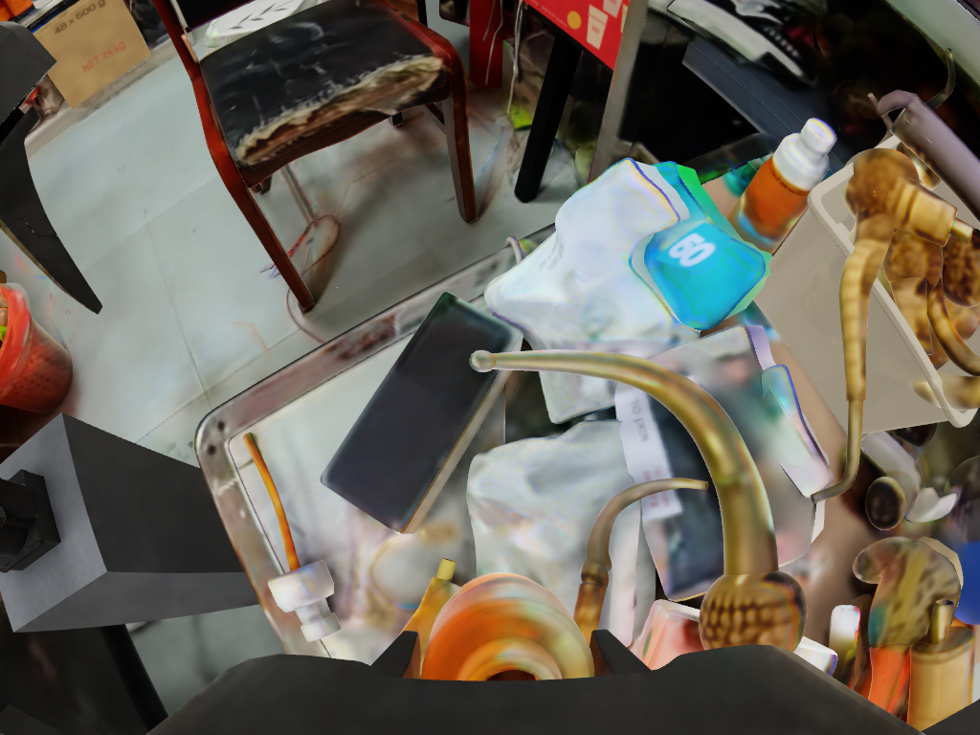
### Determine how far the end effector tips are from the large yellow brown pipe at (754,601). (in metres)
About 0.135 metres.

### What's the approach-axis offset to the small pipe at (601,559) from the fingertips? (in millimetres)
Approximately 110 millimetres.

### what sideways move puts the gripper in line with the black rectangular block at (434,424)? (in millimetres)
Probably 31 millimetres to the left.

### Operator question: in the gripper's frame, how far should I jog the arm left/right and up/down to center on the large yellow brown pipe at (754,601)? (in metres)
The gripper should go 0.116 metres to the right and 0.040 metres down.

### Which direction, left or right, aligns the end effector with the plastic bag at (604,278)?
Right.

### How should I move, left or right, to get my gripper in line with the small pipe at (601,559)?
Should be right.

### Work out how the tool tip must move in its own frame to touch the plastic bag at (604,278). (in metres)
Measured from the fingertips in gripper coordinates, the plastic bag at (604,278) lies 0.061 metres to the right, 0.092 metres up and 0.171 metres forward.

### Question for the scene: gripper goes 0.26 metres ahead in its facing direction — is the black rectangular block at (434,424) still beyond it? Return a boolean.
false

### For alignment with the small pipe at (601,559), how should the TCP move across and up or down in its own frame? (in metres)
In gripper coordinates, pointing the fingers straight at the small pipe at (601,559) calls for a shift of 0.054 metres to the right and 0.044 metres down.

